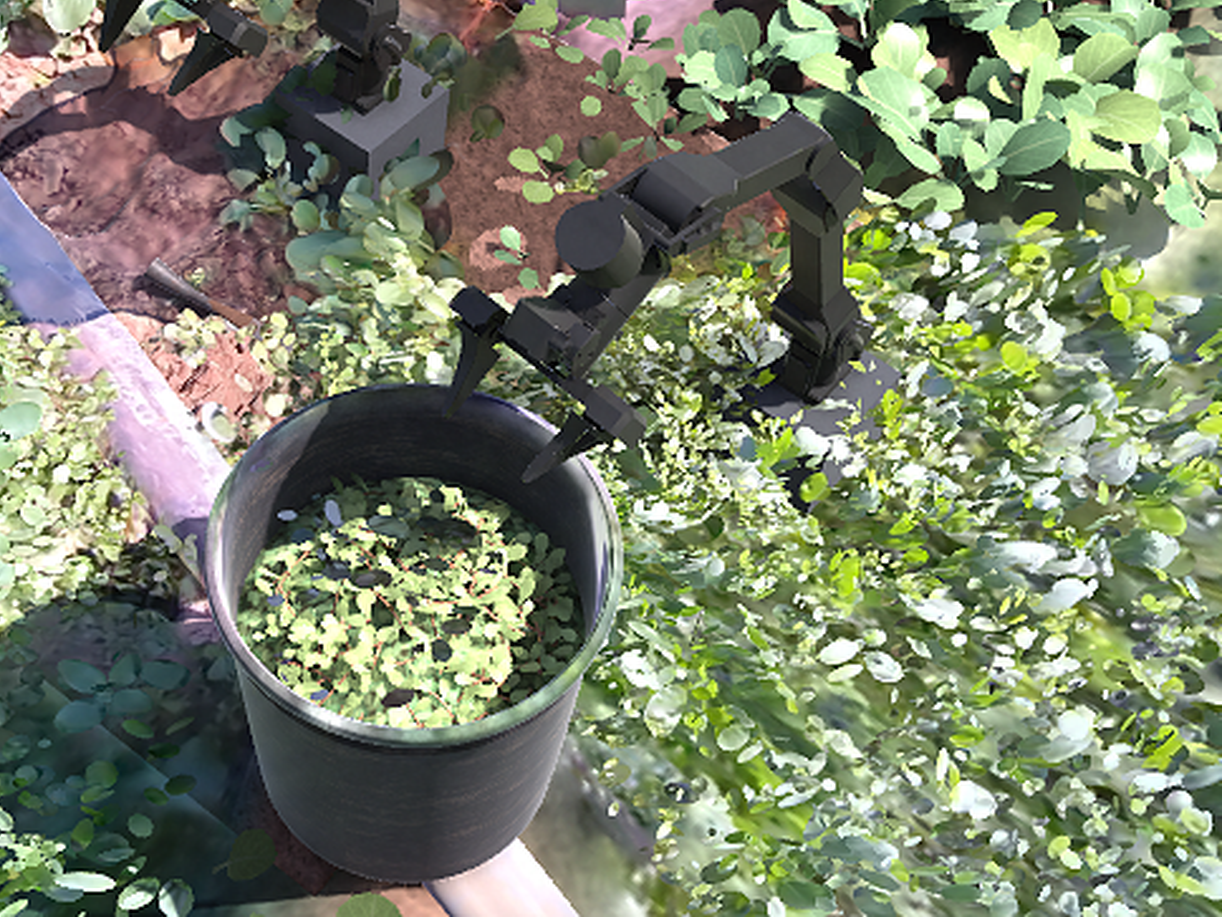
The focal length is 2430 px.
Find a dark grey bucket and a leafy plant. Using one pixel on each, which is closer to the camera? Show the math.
Dark grey bucket: pixel (435, 718), depth ≈ 202.2 cm
Leafy plant: pixel (751, 463), depth ≈ 244.2 cm
Depths: 202.2 < 244.2
Closer to the camera: dark grey bucket
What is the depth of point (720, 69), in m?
2.885
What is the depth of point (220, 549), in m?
2.023
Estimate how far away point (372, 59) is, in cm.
265.0
